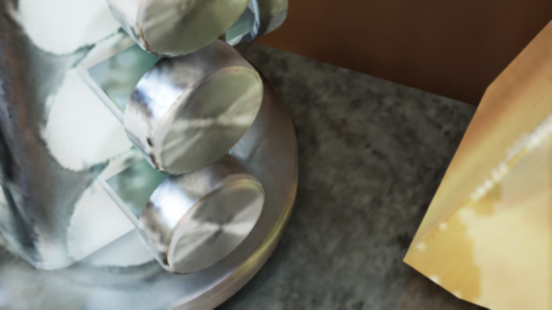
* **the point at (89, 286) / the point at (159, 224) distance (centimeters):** 6.8
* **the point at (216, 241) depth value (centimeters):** 47.4
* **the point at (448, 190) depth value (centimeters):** 51.7
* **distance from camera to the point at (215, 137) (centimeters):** 43.2
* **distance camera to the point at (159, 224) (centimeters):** 45.3
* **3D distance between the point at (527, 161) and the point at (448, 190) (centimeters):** 7.5
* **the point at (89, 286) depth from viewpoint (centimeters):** 50.6
